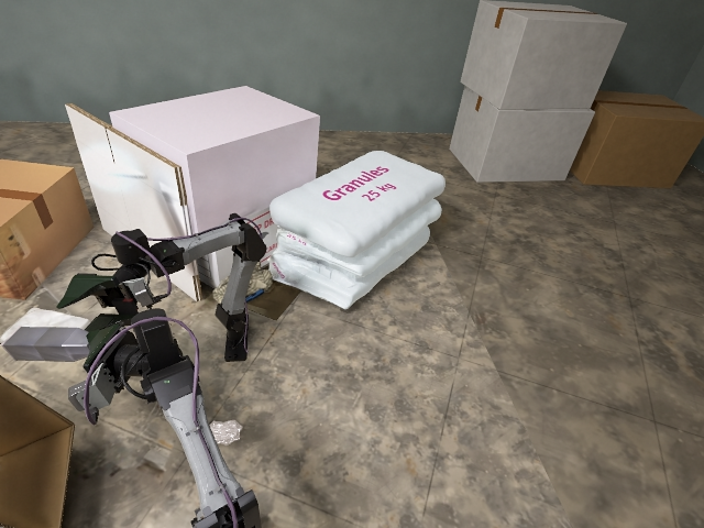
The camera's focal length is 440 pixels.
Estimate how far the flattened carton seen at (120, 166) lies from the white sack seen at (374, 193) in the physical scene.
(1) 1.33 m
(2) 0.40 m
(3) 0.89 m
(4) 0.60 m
(3)
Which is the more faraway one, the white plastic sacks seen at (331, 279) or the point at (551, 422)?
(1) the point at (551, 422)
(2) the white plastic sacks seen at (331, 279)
(2)
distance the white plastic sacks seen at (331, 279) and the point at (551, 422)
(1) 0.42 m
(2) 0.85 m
(2)
